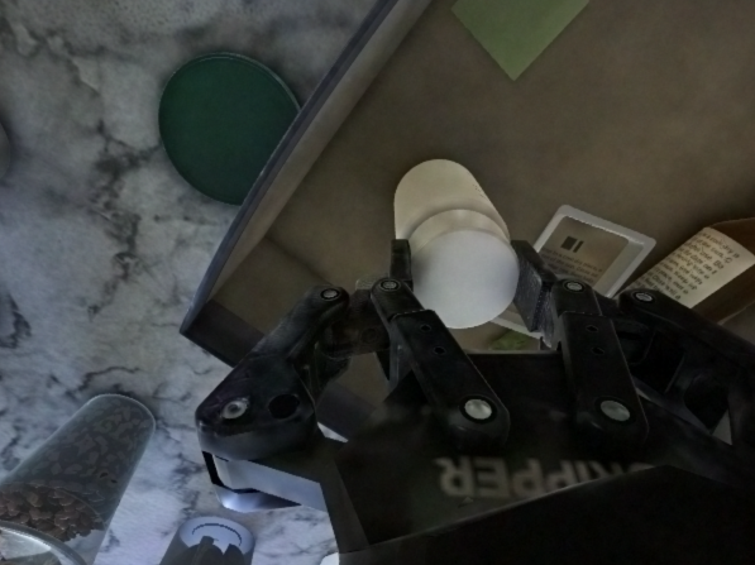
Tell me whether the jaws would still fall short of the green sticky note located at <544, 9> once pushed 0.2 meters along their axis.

No

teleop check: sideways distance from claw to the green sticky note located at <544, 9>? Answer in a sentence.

The side-to-side move that centers the gripper on the green sticky note located at <544, 9> is 2.1 inches to the right.

